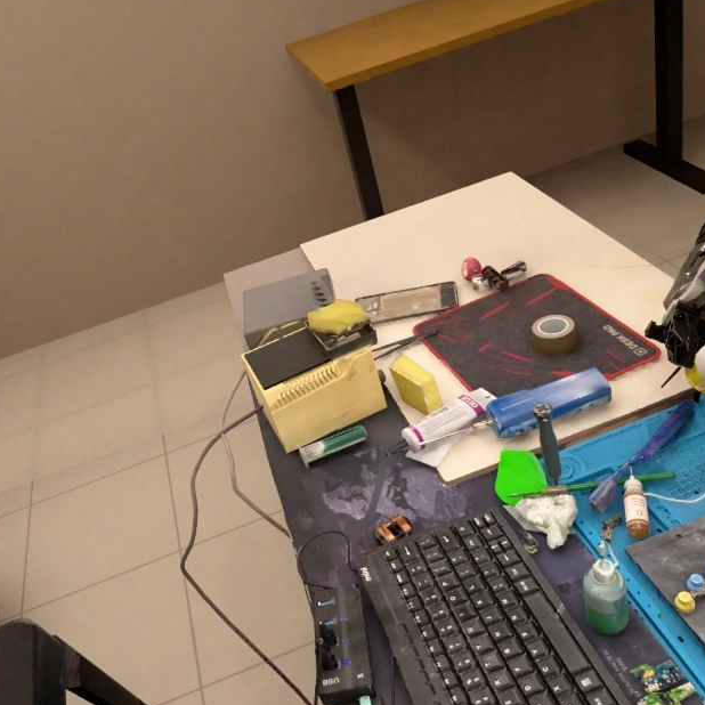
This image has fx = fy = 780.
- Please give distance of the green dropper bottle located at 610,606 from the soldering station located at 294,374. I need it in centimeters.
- About 42.2 cm.
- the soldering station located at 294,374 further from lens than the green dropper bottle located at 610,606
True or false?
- true
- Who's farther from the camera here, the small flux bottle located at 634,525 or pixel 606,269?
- Looks like pixel 606,269.
